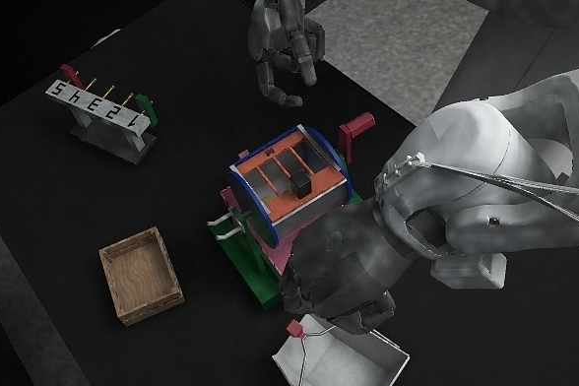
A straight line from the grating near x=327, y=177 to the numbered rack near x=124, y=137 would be 415 mm long.
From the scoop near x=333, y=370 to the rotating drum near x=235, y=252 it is 200 mm.
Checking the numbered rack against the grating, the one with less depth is the grating.
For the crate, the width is 92 mm.
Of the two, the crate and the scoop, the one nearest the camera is the scoop.
